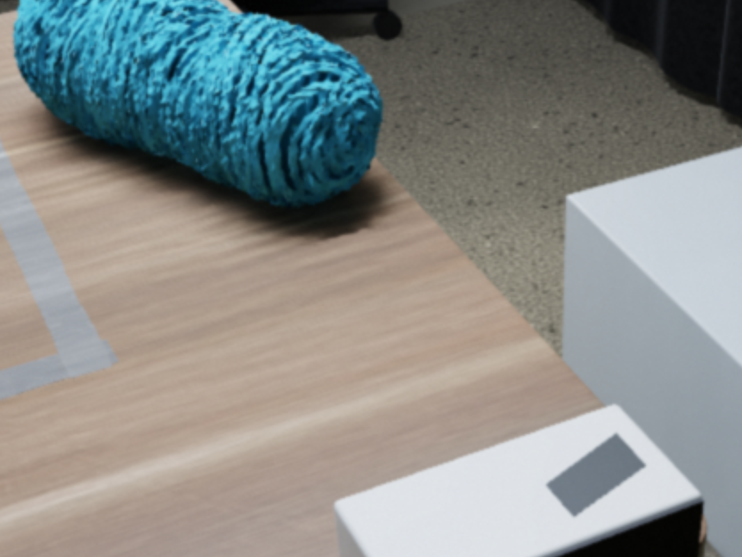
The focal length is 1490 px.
The true width of the blue yarn is 9.8 cm.
In camera coordinates, the blue yarn has a depth of 85.9 cm.
The camera sees the small white box at a depth of 61.5 cm.
